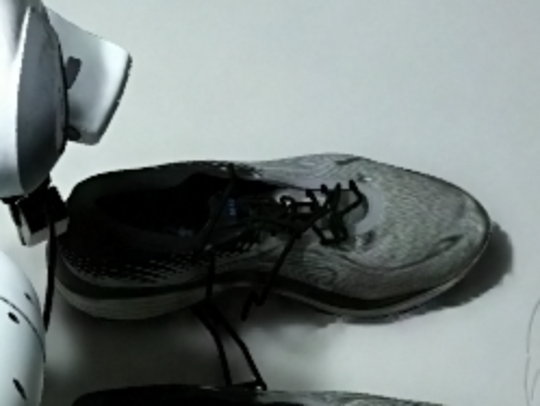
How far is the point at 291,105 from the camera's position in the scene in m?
4.469

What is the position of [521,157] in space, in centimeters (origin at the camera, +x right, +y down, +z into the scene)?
(16.8, -3.0, 444.2)

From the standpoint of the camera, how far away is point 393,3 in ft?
14.751

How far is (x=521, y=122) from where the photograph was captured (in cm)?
445.3

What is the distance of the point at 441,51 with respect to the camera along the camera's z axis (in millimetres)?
4479

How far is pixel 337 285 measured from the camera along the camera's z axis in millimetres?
4361

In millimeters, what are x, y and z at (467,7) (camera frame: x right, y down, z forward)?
(133, -132, 4491)

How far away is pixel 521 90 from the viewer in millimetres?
4463

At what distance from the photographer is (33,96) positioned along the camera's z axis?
397.0 cm

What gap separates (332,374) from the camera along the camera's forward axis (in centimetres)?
438.5

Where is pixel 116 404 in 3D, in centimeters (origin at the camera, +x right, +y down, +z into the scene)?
(-9.9, 13.0, 428.5)

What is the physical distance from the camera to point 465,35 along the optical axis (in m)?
4.482
